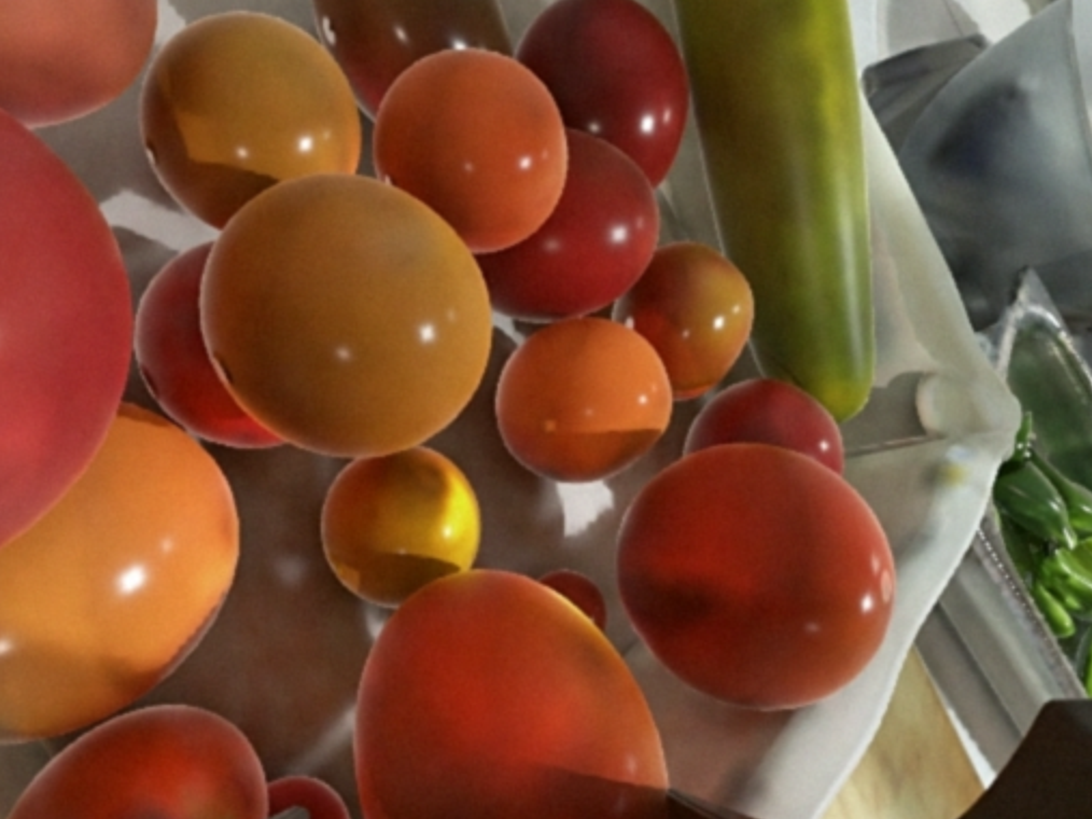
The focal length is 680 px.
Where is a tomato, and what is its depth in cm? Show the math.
Pixel: (500, 162)
Endpoints: (396, 79), (555, 204)
Span in the image = √((555 − 396)² + (204 − 79)²) = 202 px
Actual span ≈ 5.3 cm
Distance from the camera = focal length × actual span / span in the image = 680 × 5.3 / 202 = 17.8 cm
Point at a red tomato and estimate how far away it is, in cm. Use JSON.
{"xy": [483, 699], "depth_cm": 13.5}
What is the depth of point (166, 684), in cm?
18.6
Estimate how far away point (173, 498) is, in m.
0.145
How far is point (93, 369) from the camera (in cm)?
9.7
